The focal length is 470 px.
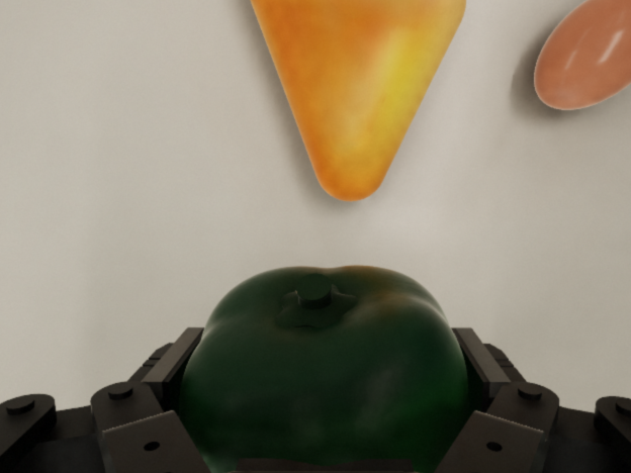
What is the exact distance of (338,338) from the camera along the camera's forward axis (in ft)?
0.349

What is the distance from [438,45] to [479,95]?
5.9 centimetres

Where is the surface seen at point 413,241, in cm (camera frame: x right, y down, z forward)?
(5.3, 0.2, 25.1)

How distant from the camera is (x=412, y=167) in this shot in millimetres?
244

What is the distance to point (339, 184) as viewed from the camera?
20.2cm

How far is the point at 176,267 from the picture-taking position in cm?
25.7

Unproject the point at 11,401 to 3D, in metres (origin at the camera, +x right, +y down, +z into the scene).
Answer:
(-0.062, 0.034, 0.099)

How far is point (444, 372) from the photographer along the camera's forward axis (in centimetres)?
10.3

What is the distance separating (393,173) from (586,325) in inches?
5.47

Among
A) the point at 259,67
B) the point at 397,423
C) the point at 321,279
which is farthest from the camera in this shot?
the point at 259,67

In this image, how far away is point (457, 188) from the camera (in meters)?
0.245

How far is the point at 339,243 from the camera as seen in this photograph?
252mm

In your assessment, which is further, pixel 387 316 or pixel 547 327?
pixel 547 327

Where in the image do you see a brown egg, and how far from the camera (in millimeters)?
[620,48], 190 millimeters

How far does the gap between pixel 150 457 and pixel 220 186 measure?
0.185 metres

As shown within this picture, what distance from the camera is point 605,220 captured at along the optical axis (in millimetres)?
246

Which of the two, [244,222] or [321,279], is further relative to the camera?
[244,222]

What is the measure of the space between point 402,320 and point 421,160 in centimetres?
15.3
